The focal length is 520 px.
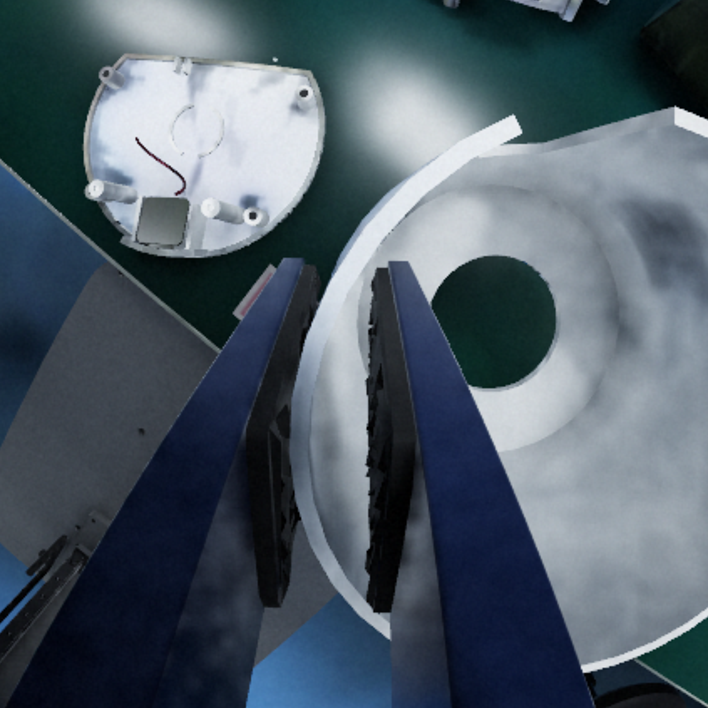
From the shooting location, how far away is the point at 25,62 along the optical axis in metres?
0.148

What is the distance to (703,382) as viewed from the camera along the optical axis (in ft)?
0.284

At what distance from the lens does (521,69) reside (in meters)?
0.150

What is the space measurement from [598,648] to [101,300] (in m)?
0.645

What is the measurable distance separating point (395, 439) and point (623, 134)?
0.048 m

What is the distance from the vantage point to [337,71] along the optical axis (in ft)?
0.494

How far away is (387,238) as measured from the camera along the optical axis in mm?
118

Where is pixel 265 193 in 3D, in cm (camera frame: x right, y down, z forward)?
(-2.8, -5.1, 15.6)

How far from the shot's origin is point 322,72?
0.151 meters

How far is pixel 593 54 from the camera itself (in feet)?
0.484

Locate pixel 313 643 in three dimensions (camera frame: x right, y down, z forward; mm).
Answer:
(-87, 695, 1101)

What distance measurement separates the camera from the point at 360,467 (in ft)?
0.310

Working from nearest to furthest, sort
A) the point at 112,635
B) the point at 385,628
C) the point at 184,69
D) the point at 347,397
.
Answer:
the point at 112,635
the point at 385,628
the point at 347,397
the point at 184,69

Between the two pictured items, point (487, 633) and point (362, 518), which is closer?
point (487, 633)

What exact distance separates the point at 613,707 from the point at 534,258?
0.815m

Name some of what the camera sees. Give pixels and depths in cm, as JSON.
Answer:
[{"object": "small wired component", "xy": [161, 233], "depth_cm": 14.5}]

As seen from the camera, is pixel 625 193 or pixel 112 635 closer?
pixel 112 635

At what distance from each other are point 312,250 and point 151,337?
1.629 feet
